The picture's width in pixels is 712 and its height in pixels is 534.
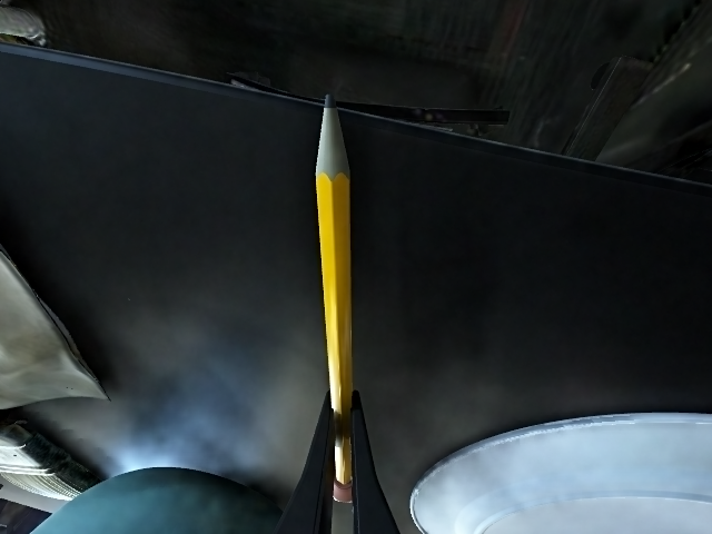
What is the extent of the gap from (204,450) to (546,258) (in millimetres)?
193

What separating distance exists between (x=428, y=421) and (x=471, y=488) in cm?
4.6

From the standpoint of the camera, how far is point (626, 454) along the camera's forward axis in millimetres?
102

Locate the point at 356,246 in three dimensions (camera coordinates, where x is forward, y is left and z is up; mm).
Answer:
(78, 0, 6)

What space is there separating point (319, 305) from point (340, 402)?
0.107ft

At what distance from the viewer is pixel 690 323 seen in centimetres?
7.8

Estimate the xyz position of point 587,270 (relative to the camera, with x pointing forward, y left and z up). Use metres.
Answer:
(0.073, -0.061, -0.001)

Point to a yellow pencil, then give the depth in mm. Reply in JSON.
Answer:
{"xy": [330, 147], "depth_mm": 55}

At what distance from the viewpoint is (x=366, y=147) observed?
6.4 cm

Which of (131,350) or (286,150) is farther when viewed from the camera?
(131,350)

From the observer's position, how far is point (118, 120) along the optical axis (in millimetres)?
68

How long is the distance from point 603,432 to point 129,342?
185 mm

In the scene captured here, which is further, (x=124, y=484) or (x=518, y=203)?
(x=124, y=484)

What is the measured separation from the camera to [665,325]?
7.9cm

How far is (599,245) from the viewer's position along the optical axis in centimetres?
7.0

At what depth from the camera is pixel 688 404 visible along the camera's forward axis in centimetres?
9.4

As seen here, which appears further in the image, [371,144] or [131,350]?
[131,350]

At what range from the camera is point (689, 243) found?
0.218 ft
